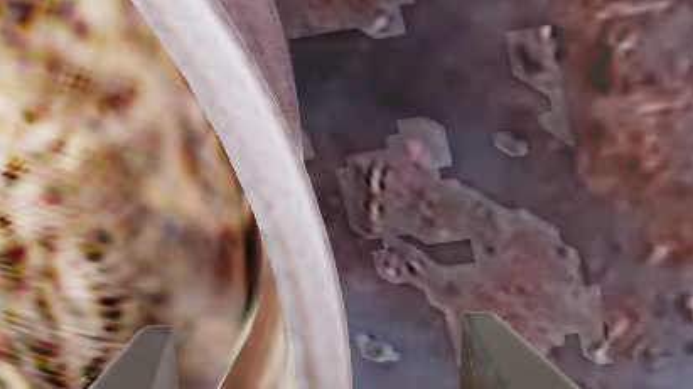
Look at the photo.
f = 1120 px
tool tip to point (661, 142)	0.120 metres.
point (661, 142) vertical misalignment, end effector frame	0.029 metres down.
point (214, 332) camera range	0.142 metres.
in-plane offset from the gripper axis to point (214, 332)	0.012 metres to the left; 0.013 metres down.
